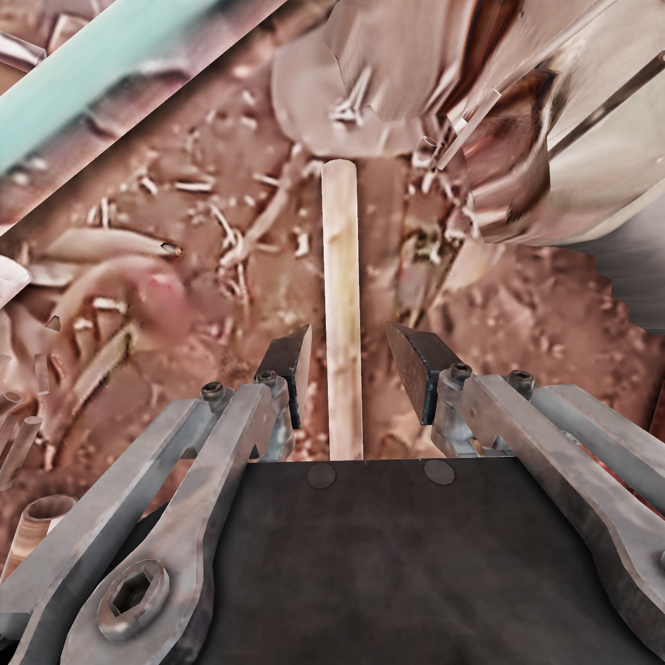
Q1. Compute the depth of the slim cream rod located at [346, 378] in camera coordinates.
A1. around 0.131m

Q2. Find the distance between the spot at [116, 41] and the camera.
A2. around 0.108m

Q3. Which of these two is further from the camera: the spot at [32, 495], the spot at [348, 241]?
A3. the spot at [32, 495]

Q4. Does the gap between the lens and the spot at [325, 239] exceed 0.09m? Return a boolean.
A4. true

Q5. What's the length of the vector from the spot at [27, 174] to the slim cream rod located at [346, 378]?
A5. around 0.178m

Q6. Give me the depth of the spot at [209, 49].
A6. around 0.124m

